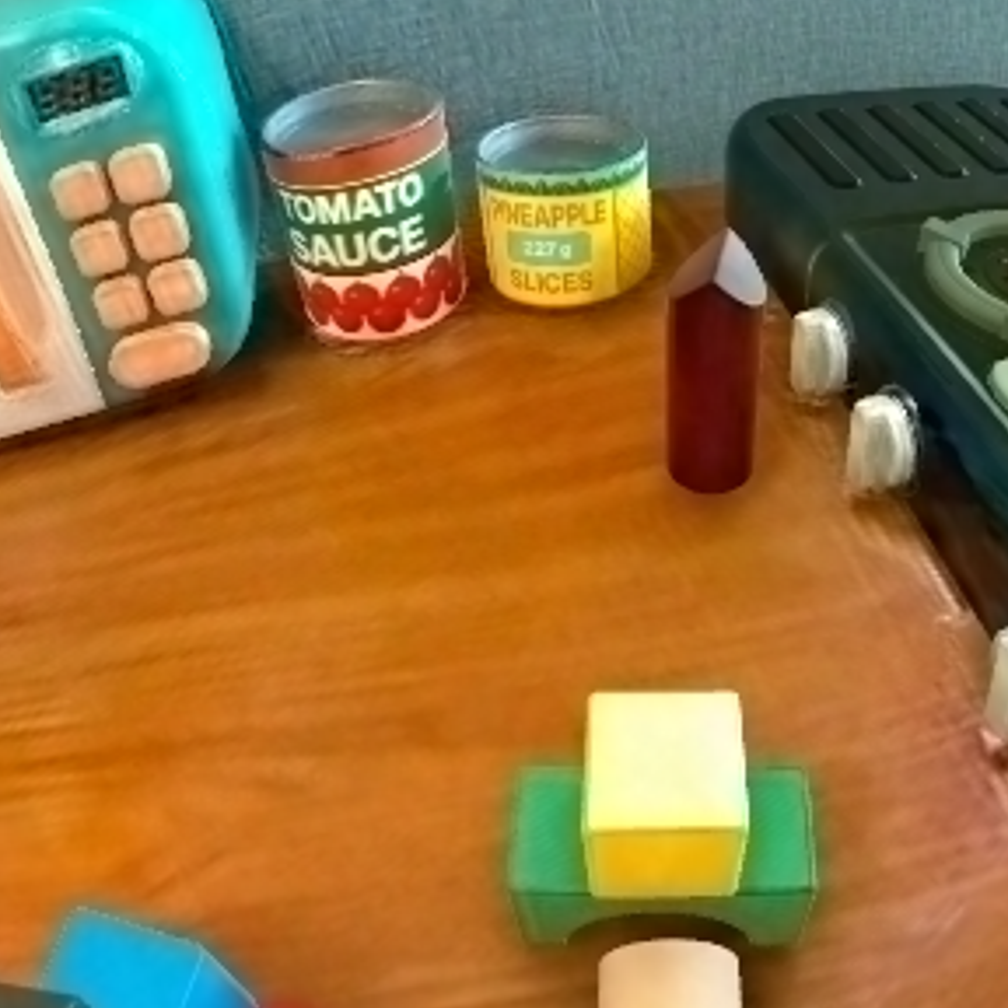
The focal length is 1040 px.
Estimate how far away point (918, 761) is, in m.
0.250
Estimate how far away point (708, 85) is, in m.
0.431
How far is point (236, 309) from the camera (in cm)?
34.1
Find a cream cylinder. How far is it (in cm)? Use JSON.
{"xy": [642, 988], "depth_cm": 18.6}
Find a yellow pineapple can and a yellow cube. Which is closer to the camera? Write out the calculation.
Yellow pineapple can: at (561, 173), depth ≈ 34.9 cm
Yellow cube: at (659, 750), depth ≈ 18.7 cm
Comparison: 18.7 < 34.9
Answer: yellow cube
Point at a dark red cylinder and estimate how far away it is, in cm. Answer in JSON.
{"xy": [698, 320], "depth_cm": 27.2}
